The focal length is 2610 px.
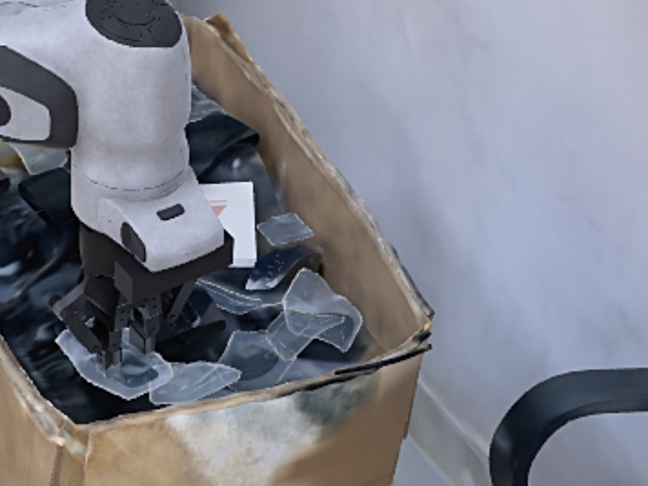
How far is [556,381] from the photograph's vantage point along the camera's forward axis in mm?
2382

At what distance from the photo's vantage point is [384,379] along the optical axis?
2075 millimetres

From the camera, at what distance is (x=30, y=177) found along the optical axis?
2.25 m

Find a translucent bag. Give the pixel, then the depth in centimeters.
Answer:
(139, 370), 206.2 centimeters

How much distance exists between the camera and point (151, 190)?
1.92 metres

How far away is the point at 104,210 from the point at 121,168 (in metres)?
0.04

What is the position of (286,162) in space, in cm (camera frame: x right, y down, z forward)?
(-3.3, -7.0, 228.8)

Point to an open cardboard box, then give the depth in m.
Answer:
[30,445], 2.028 m

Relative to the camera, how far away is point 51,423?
78.25 inches

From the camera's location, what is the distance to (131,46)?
1.85 meters

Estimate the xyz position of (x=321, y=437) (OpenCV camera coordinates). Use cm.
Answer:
(-0.2, 15.6, 208.7)

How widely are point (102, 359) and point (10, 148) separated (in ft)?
1.25

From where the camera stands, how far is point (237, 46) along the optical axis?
2352 mm

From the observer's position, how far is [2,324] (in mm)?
2176
